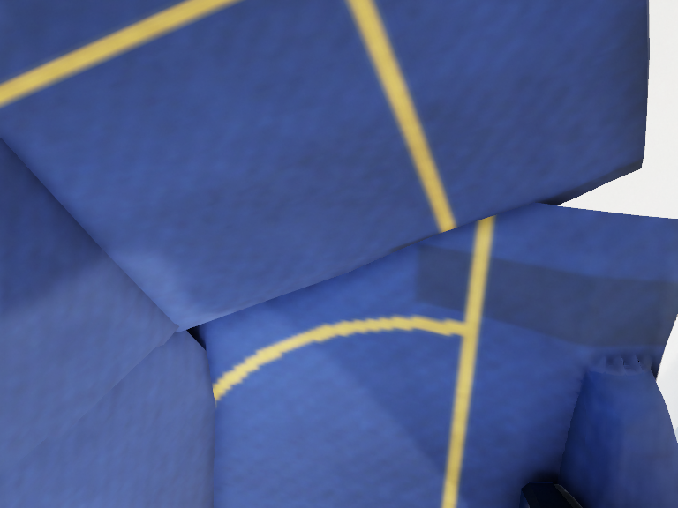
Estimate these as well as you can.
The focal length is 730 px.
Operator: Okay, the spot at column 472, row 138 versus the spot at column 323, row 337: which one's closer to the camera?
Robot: The spot at column 472, row 138
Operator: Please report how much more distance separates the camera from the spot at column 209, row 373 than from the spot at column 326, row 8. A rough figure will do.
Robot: Approx. 5 centimetres
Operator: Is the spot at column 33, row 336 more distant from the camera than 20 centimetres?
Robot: No
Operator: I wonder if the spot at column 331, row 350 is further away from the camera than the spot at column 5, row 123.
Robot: Yes
